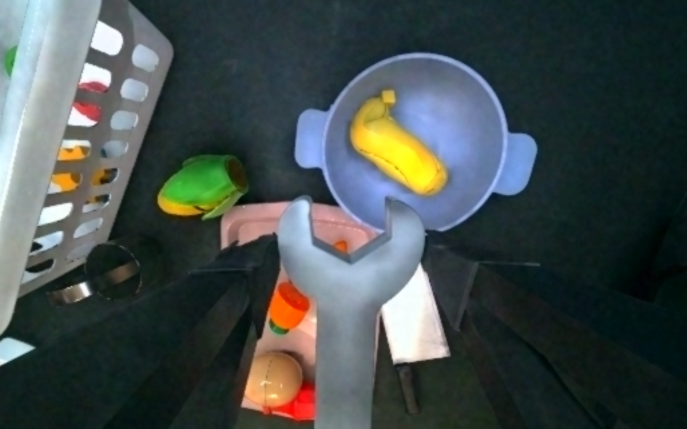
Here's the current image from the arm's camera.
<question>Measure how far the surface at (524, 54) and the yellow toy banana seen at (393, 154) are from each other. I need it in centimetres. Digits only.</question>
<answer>13.9</answer>
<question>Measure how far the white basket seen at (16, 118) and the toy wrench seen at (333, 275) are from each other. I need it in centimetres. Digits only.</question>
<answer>17.1</answer>
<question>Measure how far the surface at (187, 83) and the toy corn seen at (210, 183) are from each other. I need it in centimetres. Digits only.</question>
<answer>10.4</answer>
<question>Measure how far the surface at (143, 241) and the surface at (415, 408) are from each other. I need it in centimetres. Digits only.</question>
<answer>30.8</answer>
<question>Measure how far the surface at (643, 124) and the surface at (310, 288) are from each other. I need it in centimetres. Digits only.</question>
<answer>29.7</answer>
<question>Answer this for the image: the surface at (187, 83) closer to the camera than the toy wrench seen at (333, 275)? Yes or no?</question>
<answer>No.</answer>
